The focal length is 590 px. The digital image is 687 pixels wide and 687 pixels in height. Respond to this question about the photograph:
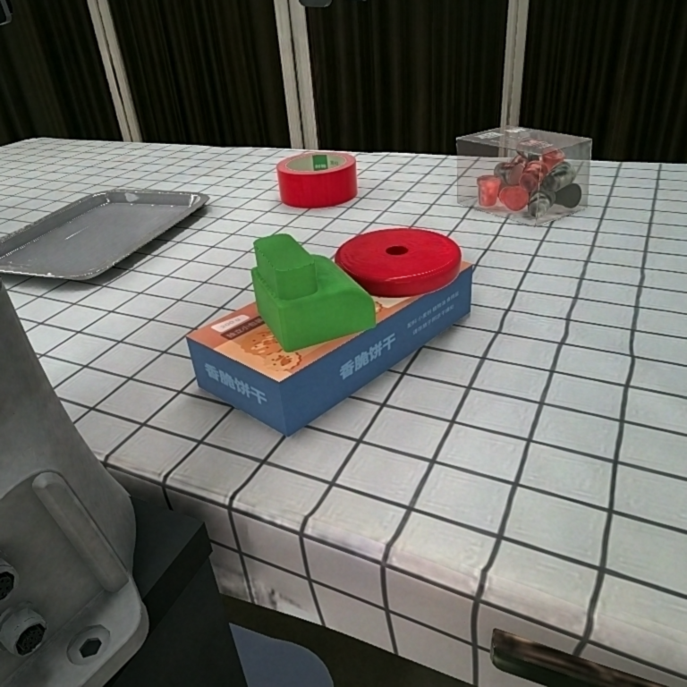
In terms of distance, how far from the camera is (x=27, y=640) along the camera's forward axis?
8.40 inches

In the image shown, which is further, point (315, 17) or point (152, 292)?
point (315, 17)

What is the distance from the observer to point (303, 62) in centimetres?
125.9

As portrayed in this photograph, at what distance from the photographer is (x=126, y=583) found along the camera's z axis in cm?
26.0

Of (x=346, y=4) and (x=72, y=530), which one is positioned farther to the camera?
(x=346, y=4)

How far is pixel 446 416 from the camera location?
37.8cm

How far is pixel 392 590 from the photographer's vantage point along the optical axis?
1.004 ft

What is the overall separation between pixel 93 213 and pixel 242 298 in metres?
0.355

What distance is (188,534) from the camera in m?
0.286

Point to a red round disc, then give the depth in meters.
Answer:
[402, 256], 0.442 meters

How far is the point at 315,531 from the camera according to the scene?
31.2 centimetres

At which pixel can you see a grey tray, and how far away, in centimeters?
(139, 219), 73.6 centimeters

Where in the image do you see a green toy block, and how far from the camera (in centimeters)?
(292,310), 35.9 centimeters

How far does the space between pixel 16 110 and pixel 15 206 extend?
77.5 centimetres

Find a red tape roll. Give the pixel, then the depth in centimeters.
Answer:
[295,180], 71.6 centimeters

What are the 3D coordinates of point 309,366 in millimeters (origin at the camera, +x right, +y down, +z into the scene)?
(-21, 14, 361)

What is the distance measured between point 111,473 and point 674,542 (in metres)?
0.318

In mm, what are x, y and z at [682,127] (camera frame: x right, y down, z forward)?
(601, -383, 1038)

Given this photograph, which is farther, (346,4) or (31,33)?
(31,33)

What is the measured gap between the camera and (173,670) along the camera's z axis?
1.036ft

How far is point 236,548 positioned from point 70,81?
1.482 m
